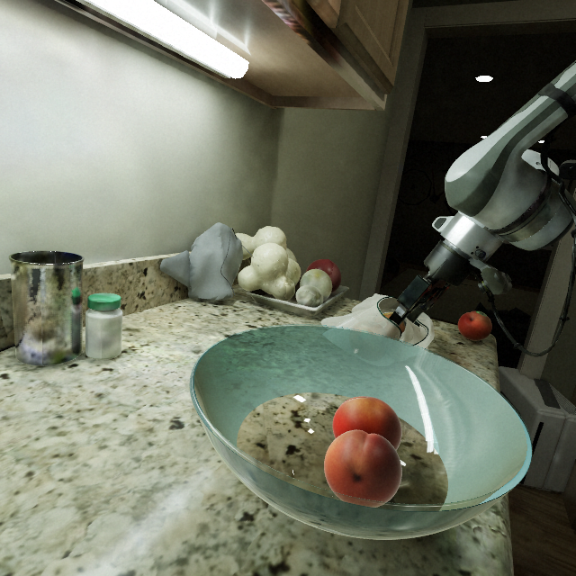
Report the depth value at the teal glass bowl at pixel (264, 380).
Roughly 45.1 cm

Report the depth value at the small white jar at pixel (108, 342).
Roughly 54.2 cm

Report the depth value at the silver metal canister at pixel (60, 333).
Roughly 51.1 cm

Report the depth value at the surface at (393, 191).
Roughly 217.9 cm

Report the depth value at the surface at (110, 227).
Roughly 67.7 cm

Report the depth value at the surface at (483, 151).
Roughly 50.6 cm

